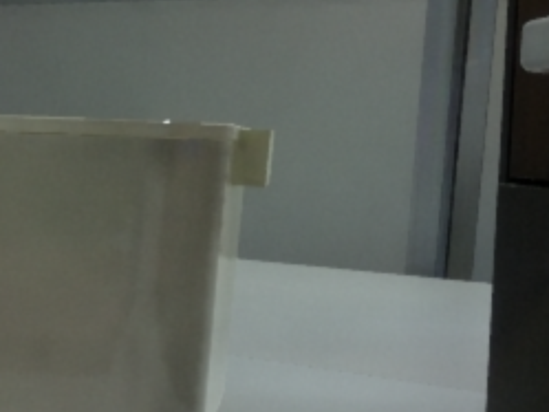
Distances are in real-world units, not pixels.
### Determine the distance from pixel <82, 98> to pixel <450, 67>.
0.5 metres

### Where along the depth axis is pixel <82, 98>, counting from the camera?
1.7 metres

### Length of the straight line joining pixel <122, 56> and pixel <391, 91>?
0.4 metres

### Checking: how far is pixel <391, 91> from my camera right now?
1.4 metres

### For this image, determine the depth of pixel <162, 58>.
1.6 metres

